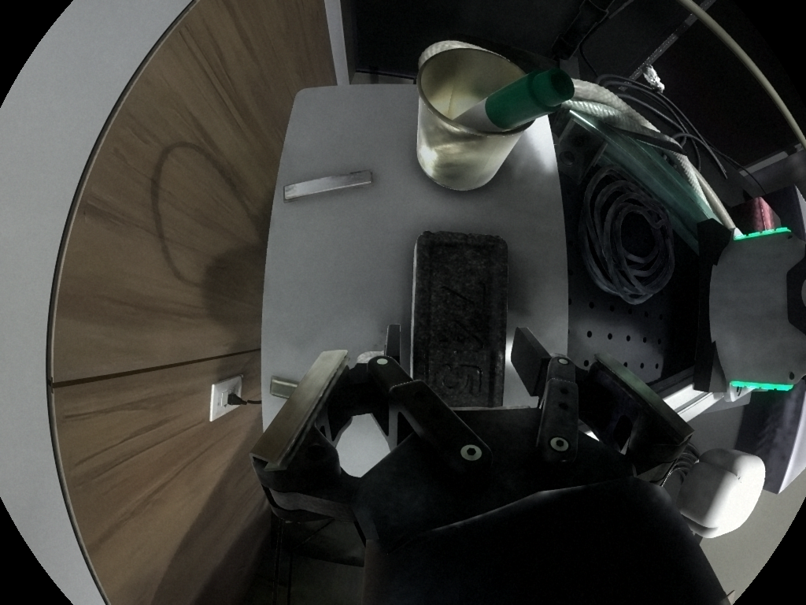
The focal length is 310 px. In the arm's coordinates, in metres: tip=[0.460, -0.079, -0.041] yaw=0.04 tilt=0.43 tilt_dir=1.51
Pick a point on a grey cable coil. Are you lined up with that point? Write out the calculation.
Grey cable coil: pixel (655, 286)
Where the gripper would land: (453, 335)
Gap right in the picture ≈ 0.202 m
Gap up in the picture ≈ 0.042 m
Picture right, in the arm's axes = (cos(yaw), sin(yaw)) = (cos(0.04), sin(0.04)) = (0.999, 0.040)
Picture up, in the arm's axes = (-sin(yaw), cos(yaw)) = (-0.040, 0.999)
Move = gap right × picture right + gap up × picture up = 0.202 × (0.999, 0.040) + 0.042 × (-0.040, 0.999) = (0.200, 0.050) m
New position = tip + move = (0.460, -0.079) + (0.200, 0.050) = (0.660, -0.029) m
Distance to move = √(0.200² + 0.050²) = 0.206 m
Lined up (within 0.02 m)? 0.206 ≥ 0.02, so no
